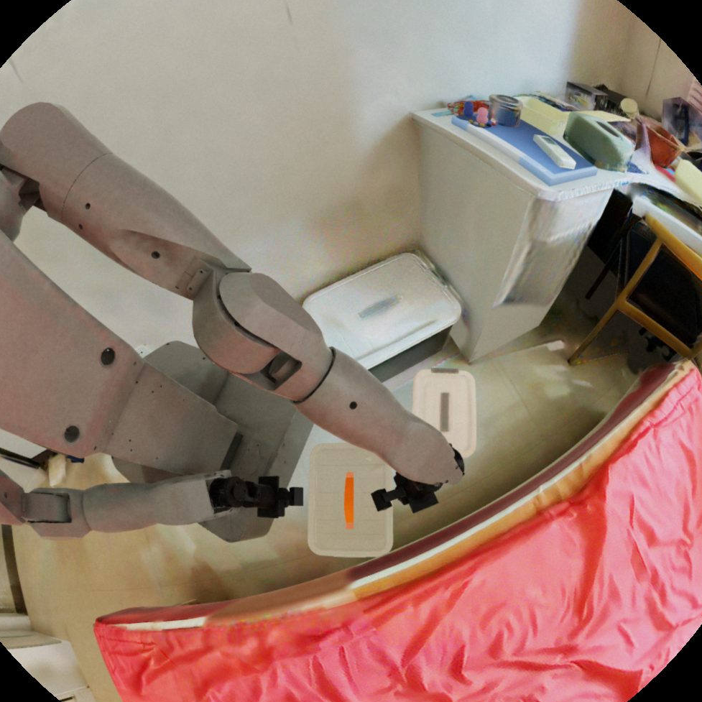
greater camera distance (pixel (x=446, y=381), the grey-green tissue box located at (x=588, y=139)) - pixel (x=446, y=381)
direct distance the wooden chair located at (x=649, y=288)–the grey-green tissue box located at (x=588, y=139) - 0.565 meters
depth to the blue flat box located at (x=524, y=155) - 0.453 meters
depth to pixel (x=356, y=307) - 0.989 meters
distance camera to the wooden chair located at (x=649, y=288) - 0.658 meters
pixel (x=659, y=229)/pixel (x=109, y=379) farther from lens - pixel (x=659, y=229)
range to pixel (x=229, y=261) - 0.353 meters
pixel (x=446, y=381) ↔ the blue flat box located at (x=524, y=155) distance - 0.679 meters
